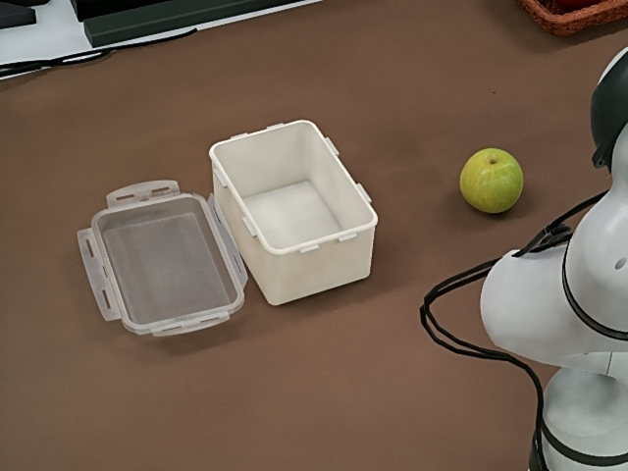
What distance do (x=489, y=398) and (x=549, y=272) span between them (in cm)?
47.8

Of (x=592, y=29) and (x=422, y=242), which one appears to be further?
(x=592, y=29)

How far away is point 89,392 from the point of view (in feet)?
5.998

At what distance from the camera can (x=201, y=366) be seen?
1861 millimetres

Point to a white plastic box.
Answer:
[307, 188]

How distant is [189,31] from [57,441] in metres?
0.786

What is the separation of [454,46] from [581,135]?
0.864 feet

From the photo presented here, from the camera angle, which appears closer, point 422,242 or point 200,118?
point 422,242

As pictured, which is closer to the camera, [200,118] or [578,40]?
[200,118]

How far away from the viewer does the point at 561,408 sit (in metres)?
1.512

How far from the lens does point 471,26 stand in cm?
235.9

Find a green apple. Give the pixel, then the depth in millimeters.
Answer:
[500, 190], 2018 millimeters

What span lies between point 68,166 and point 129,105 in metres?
0.151

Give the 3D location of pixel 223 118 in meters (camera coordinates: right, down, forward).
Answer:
(-0.130, -0.168, 2.194)

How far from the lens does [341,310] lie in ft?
6.334

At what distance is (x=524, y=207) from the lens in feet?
6.797

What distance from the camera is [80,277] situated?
1964mm

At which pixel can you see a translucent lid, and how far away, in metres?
[178,234], 2.021 metres

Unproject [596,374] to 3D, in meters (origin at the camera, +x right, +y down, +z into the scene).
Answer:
(0.279, 0.137, 1.515)

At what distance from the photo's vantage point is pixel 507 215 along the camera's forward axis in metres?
2.060
